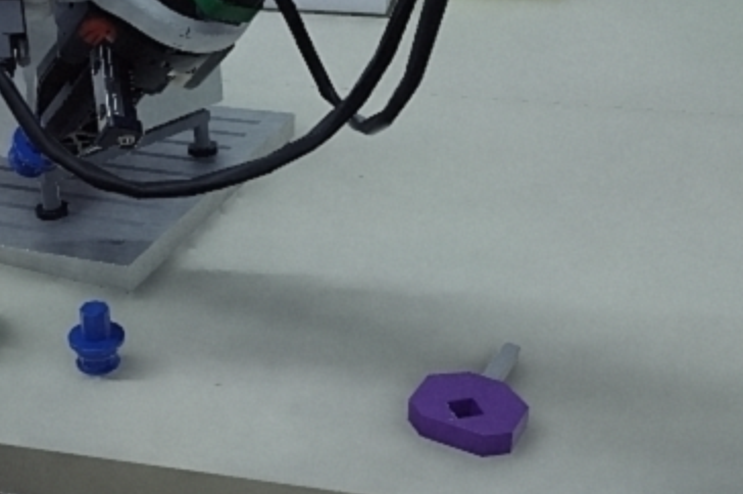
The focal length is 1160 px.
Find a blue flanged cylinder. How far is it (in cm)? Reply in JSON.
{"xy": [94, 341], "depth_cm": 46.0}
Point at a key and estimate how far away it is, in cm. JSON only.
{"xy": [499, 423], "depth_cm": 41.6}
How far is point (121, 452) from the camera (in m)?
0.42
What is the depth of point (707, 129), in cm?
68.2
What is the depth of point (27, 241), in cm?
54.7
